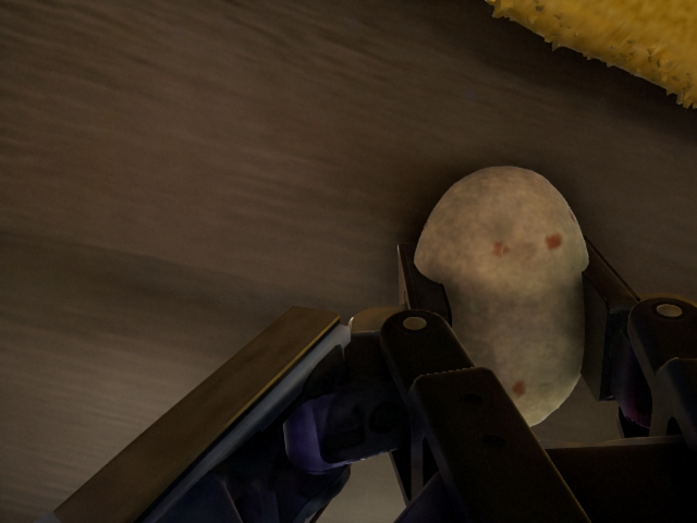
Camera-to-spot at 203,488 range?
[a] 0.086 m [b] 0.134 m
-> a
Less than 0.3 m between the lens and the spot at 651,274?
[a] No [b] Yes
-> b
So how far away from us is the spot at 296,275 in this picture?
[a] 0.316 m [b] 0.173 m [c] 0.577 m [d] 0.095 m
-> b
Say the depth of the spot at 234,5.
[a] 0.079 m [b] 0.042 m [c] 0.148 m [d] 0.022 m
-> c
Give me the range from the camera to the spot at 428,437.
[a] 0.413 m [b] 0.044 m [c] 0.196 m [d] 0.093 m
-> d
